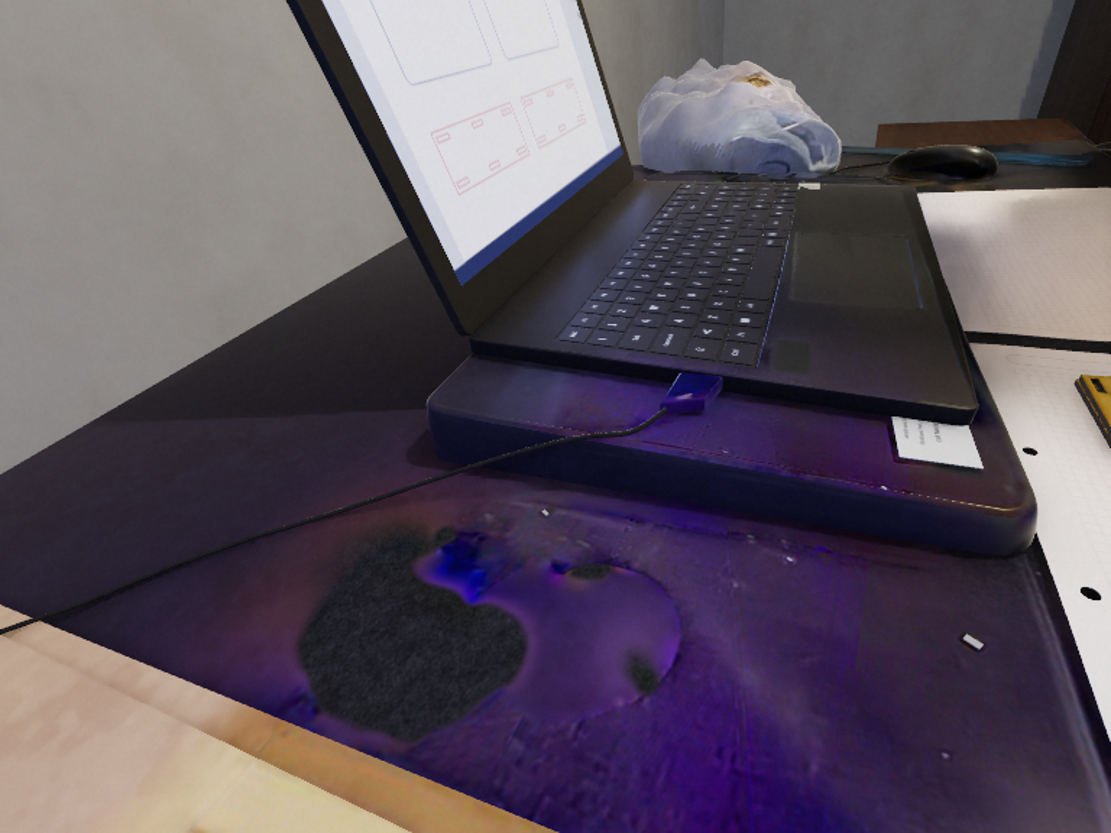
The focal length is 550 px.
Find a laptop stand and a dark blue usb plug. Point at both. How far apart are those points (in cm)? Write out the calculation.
Laptop stand: pixel (809, 454), depth ≈ 24.4 cm
Dark blue usb plug: pixel (693, 395), depth ≈ 27.0 cm
Offset across the image ≈ 5.2 cm
Depth offset = 27.0 - 24.4 = 2.6 cm
Distance = √(offset across the image² + depth offset²) = √(5.2² + 2.6²) = 5.8 cm
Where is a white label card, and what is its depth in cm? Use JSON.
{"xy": [917, 443], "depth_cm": 24.1}
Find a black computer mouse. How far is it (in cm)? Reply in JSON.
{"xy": [939, 156], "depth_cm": 59.1}
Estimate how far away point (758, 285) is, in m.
0.36
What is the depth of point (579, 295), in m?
0.37
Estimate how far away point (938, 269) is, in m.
0.35
